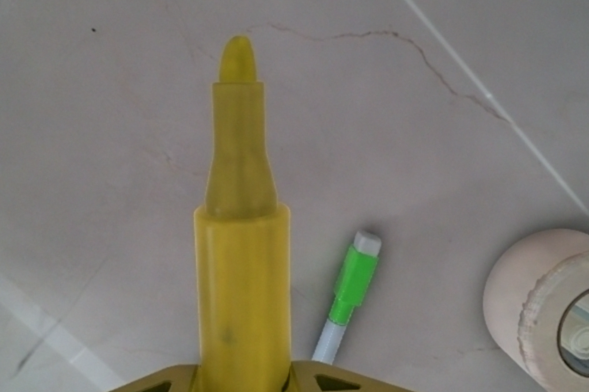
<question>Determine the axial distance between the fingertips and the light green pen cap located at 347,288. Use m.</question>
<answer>0.121 m</answer>
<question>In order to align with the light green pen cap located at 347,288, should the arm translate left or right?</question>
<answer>right</answer>
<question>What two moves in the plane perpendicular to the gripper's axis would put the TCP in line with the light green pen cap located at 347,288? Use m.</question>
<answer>right 0.045 m; down 0.070 m</answer>
